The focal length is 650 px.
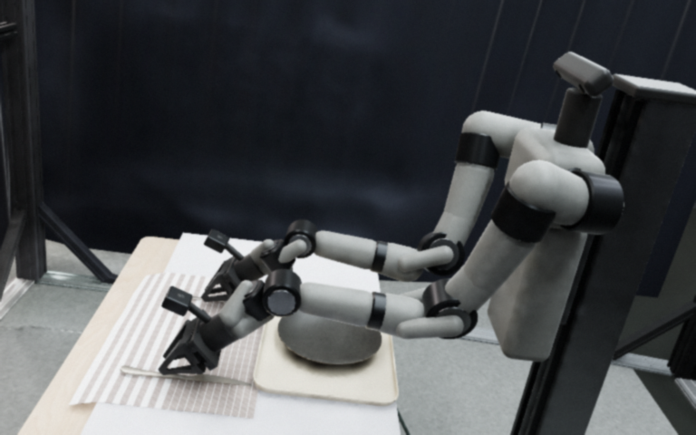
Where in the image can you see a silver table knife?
(133, 371)

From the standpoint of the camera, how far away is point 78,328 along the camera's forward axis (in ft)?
7.422

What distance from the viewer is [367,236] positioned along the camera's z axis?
279.2 cm

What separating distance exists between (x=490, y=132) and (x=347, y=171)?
1405mm

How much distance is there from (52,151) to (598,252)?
2246 millimetres

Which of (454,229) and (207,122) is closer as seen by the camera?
(454,229)

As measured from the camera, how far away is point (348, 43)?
2.430 meters

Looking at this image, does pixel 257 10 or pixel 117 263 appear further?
pixel 117 263

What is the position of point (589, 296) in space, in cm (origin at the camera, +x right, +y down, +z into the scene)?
(45.0, 14.8, 121.0)

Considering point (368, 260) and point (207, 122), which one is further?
point (207, 122)

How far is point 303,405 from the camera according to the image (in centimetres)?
113.0

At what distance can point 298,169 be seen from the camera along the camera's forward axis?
103.67 inches

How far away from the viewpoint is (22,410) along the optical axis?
1869mm

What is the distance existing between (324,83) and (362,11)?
11.94 inches

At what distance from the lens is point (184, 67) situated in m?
2.480

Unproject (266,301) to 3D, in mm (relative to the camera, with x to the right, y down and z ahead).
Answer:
(-133, 137, 1062)

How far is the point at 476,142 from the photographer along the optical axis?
1.289m

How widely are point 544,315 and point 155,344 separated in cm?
72.4
